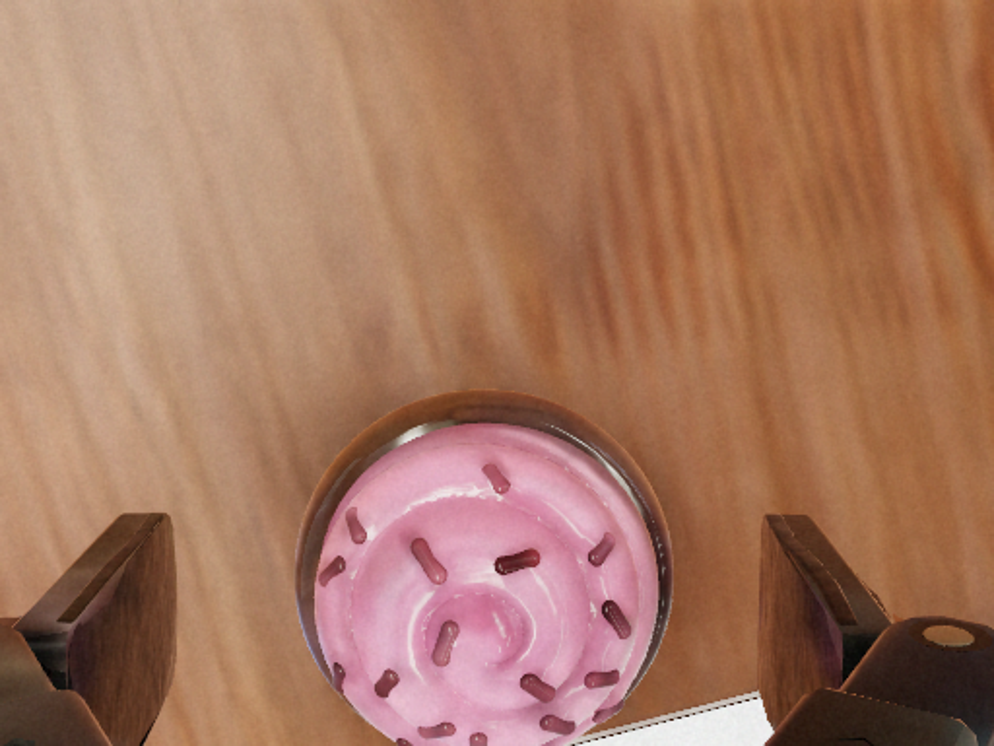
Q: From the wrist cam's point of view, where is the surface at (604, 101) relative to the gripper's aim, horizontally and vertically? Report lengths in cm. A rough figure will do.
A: 2 centimeters right / 6 centimeters up
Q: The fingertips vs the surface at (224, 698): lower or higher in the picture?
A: higher
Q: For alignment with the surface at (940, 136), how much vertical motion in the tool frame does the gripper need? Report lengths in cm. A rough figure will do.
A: 6 centimeters up
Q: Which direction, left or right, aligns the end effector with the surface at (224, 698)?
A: left
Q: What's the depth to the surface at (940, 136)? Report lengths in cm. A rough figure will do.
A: 17 centimeters
